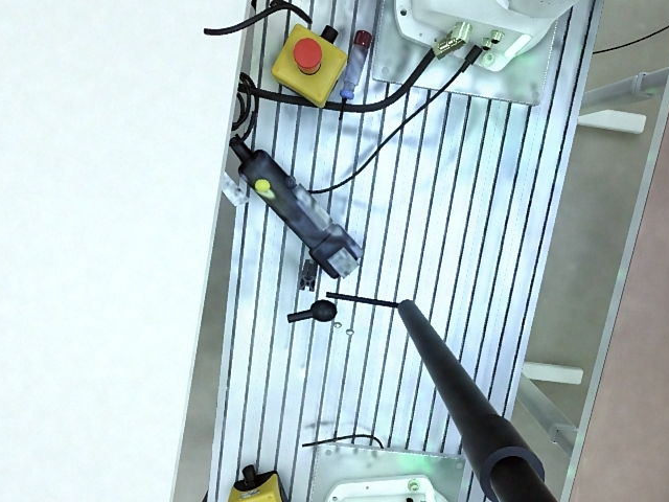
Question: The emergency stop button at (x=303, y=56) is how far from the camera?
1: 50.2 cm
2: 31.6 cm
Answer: 1

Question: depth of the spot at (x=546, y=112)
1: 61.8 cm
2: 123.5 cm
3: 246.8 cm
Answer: 1

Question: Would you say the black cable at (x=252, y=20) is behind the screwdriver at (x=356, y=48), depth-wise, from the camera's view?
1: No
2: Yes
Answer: 1

